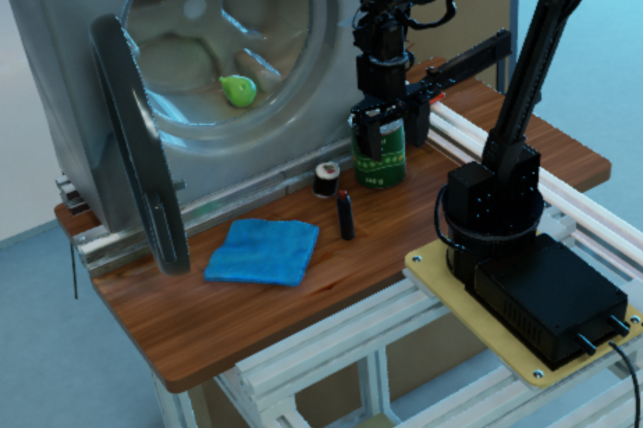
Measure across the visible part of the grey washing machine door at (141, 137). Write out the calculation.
True span: about 23.4 cm
Opposite edges: (101, 15), (187, 273)
Span in the image = sqrt((187 - 101)^2 + (273 - 15)^2) = 272 px
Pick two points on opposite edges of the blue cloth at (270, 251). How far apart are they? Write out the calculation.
True span: about 11.0 cm
Opposite edges: (217, 249), (311, 254)
Span in the image = sqrt((311 - 217)^2 + (254 - 249)^2) = 94 px
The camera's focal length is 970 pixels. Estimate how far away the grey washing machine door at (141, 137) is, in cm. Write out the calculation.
Distance from the camera = focal length * true span / span in the image = 970 * 23.4 / 272 = 83.4 cm
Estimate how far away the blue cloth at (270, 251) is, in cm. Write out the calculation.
Distance from the camera = focal length * true span / span in the image = 970 * 11.0 / 94 = 113.5 cm
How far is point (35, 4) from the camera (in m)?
0.944
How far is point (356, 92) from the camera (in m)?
1.193
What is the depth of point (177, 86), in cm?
119.4
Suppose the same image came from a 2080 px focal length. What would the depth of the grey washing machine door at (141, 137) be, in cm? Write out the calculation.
Distance from the camera = focal length * true span / span in the image = 2080 * 23.4 / 272 = 178.9 cm
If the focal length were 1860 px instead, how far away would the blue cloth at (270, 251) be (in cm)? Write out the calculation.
Distance from the camera = focal length * true span / span in the image = 1860 * 11.0 / 94 = 217.7 cm
